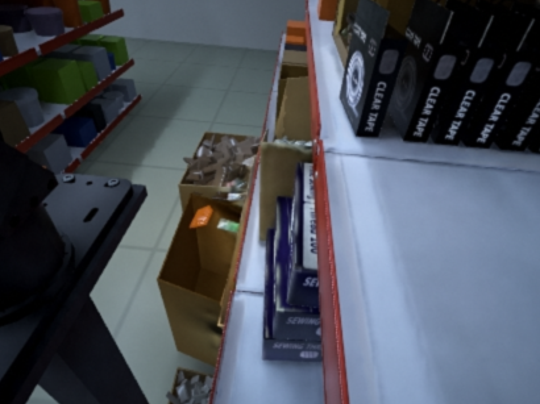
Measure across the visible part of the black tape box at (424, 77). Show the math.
Physical span ≈ 14.9 cm
Edges: (406, 140), (445, 8)
Span in the image = √((445 − 406)² + (140 − 8)²) = 138 px
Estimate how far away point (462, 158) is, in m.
0.38
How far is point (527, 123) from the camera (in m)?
0.38
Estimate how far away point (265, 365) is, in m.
0.47
